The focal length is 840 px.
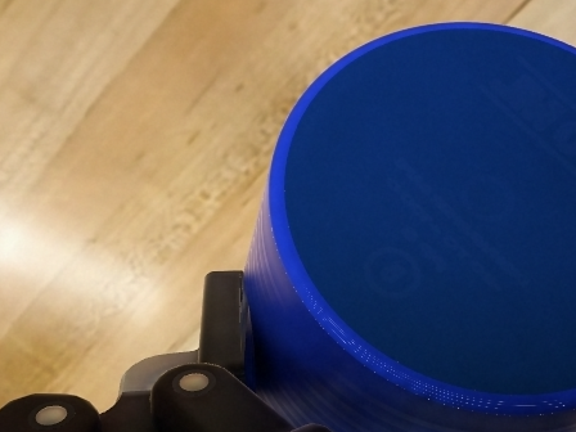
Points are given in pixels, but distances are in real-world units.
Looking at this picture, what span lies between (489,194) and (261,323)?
0.040 m

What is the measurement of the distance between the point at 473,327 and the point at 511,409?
11 millimetres

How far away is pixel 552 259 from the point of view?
0.114 meters

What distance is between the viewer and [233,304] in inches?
5.55

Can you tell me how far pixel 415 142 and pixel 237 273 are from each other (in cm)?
4.6

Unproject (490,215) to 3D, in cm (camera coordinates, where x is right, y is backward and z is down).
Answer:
(2.8, -11.8, 0.0)

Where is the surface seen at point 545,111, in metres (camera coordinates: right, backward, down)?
(0.038, -0.125, -0.016)

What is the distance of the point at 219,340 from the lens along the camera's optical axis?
0.130 m

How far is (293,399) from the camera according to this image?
0.132 meters

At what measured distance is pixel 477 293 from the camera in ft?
0.365

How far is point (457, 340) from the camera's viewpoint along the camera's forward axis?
10.7cm

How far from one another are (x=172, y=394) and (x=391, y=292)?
32mm

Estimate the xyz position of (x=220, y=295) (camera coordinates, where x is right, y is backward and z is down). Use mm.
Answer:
(-12, -144, 14)

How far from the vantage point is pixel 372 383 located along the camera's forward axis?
0.109m

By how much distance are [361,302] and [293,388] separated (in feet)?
0.090

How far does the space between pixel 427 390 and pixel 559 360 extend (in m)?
0.018

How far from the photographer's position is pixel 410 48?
129mm

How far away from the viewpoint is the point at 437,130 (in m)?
0.123
